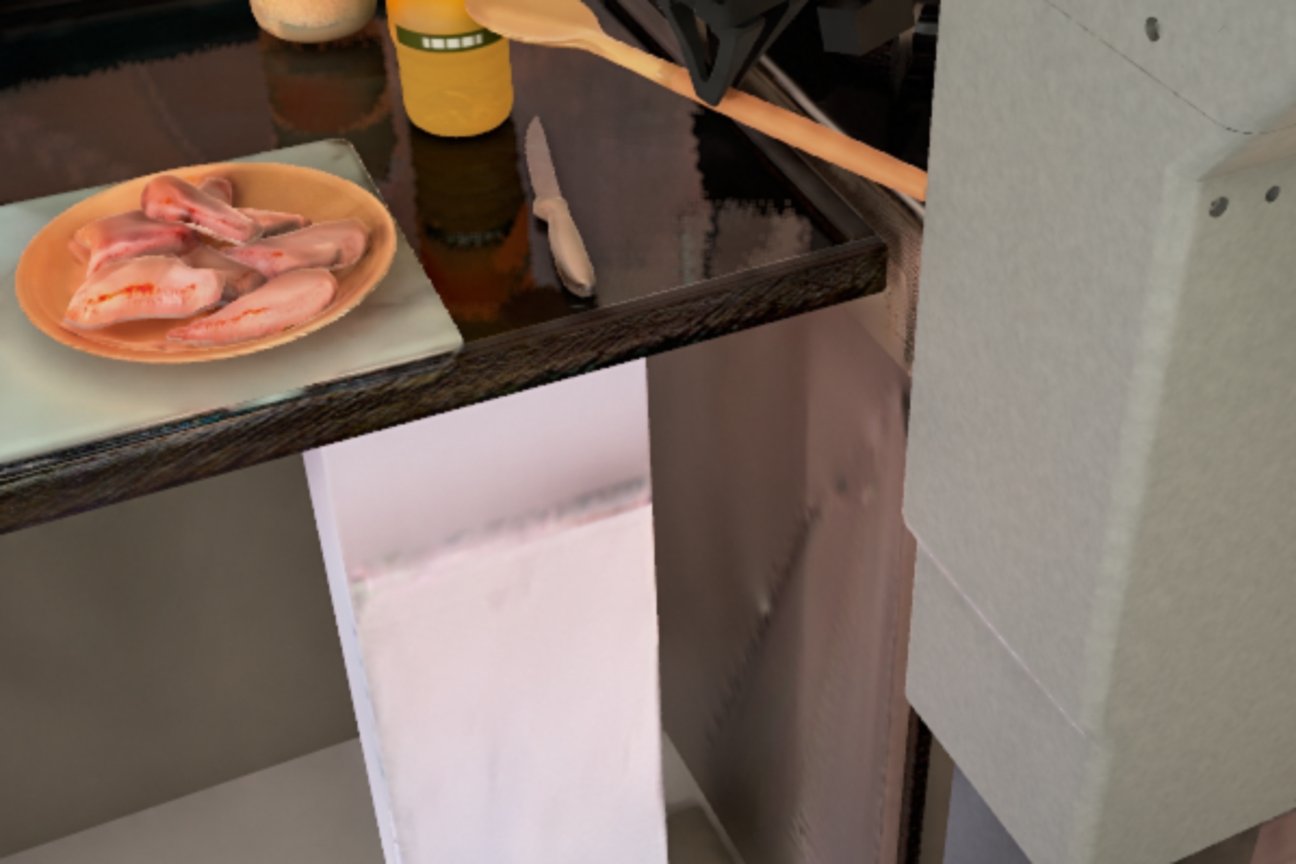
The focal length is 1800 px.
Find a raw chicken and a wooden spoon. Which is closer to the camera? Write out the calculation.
Raw chicken: at (180, 282), depth ≈ 92.5 cm
Wooden spoon: at (516, 1), depth ≈ 107.1 cm
Depths: 92.5 < 107.1
Closer: raw chicken
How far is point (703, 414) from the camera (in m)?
1.49
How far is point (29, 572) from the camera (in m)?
1.57
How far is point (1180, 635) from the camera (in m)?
0.73
